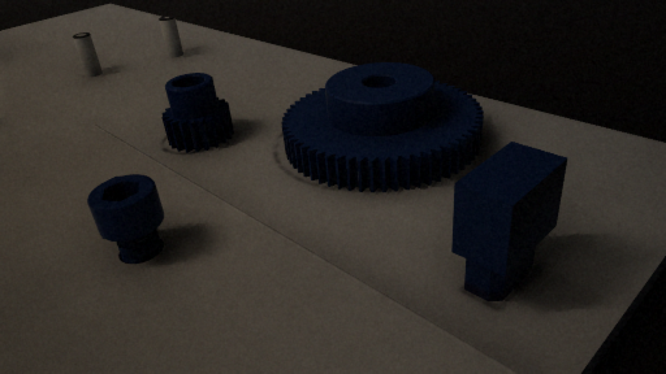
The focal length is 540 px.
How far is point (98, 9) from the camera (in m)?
0.376
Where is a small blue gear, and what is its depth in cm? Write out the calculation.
Position in the image: (195, 98)
Endpoints: (187, 74), (202, 147)
Span in the image = sqrt((202 - 187)^2 + (147 - 74)^2) = 75 px
Real span ≈ 2.6 cm
Depth = focal length * real span / span in the image = 540 * 2.6 / 75 = 18.7 cm
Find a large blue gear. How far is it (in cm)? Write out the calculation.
Position in the image: (410, 109)
Endpoints: (282, 127), (482, 127)
Span in the image = 482 - 282 = 200 px
Real span ≈ 6.0 cm
Depth = focal length * real span / span in the image = 540 * 6.0 / 200 = 16.2 cm
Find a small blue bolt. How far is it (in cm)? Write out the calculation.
Position in the image: (116, 220)
Endpoints: (115, 176), (144, 262)
Span in the image = sqrt((144 - 115)^2 + (262 - 176)^2) = 91 px
Real span ≈ 1.8 cm
Depth = focal length * real span / span in the image = 540 * 1.8 / 91 = 10.7 cm
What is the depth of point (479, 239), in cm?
10.3
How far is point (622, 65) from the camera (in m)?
0.229
